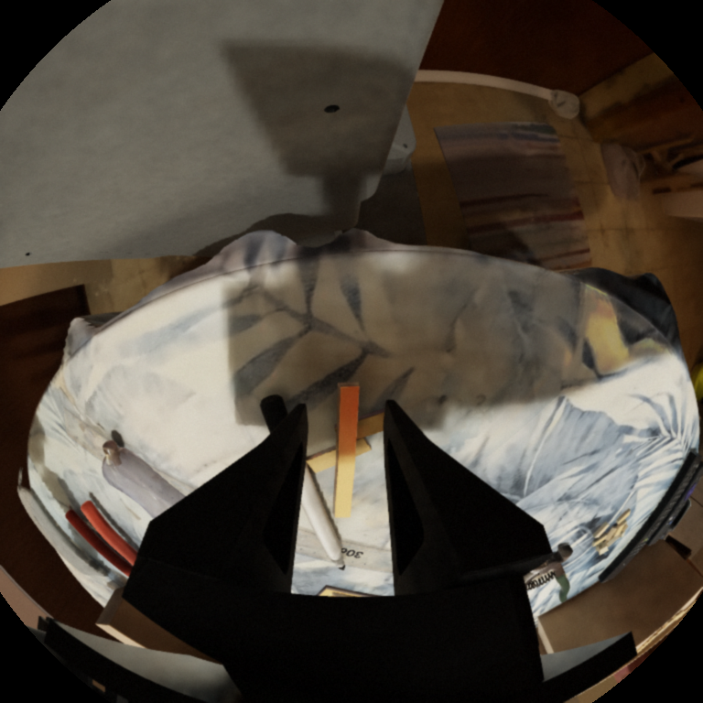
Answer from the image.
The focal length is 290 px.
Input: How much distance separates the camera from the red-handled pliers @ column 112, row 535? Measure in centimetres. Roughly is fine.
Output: 17 centimetres.
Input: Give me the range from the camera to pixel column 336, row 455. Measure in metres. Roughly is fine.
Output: 0.15 metres.
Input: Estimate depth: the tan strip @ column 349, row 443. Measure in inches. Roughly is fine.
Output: 6 inches.
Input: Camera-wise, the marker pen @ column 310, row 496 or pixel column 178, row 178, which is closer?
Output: Pixel column 178, row 178.
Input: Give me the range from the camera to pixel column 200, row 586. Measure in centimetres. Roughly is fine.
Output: 3 centimetres.
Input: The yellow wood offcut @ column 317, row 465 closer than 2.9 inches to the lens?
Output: No.
